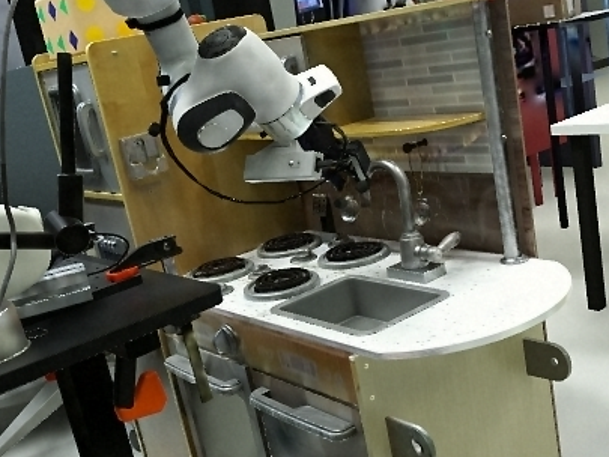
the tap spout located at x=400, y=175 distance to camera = 133 cm
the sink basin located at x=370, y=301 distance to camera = 140 cm
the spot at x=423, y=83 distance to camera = 139 cm
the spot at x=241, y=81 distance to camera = 115 cm
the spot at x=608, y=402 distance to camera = 197 cm
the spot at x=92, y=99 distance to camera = 157 cm
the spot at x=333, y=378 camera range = 120 cm
